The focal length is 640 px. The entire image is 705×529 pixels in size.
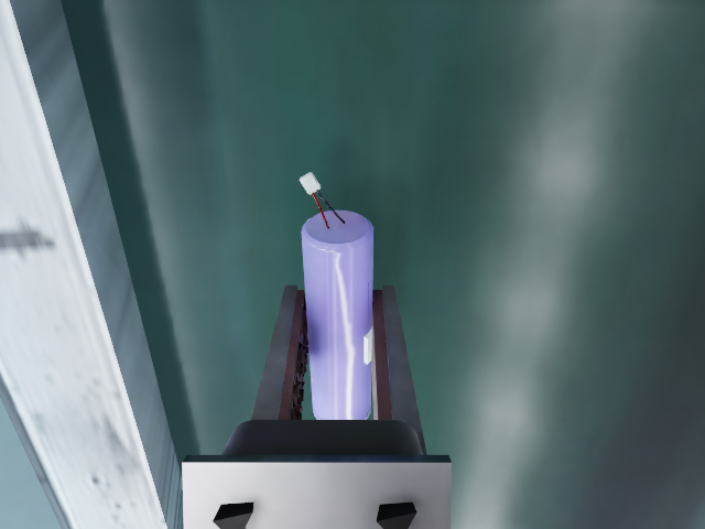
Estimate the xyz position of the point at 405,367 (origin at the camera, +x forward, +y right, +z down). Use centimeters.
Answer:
(14.7, 1.2, 2.4)

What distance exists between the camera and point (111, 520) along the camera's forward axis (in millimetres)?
230

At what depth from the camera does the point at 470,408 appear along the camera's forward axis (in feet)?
0.87

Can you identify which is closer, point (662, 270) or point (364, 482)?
point (364, 482)

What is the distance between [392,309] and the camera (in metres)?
0.17

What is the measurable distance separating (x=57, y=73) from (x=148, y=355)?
0.11m

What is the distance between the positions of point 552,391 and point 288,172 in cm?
15.0

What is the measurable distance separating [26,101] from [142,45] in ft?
0.12

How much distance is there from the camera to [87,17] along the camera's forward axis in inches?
6.19

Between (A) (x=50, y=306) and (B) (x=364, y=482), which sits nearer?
(B) (x=364, y=482)

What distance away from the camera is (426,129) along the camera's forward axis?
0.19m

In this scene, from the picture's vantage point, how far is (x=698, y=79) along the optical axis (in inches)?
7.38

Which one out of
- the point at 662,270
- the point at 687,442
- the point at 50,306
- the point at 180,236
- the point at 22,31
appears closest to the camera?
the point at 22,31

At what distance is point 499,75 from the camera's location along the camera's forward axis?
17.9 centimetres

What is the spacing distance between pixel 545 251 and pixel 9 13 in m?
0.17

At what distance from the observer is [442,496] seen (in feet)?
0.21

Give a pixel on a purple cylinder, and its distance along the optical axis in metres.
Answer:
[349, 285], 0.160 metres

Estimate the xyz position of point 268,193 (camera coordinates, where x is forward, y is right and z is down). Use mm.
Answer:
(193, -25, -21)
